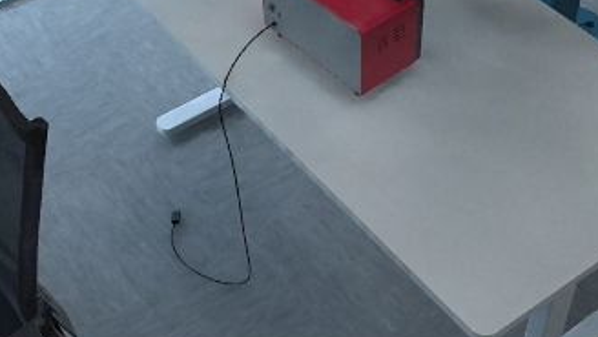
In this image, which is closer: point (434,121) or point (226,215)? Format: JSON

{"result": "point (434,121)"}

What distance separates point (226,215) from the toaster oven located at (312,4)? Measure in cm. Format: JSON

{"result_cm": 97}

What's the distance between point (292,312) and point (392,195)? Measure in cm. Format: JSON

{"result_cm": 79}

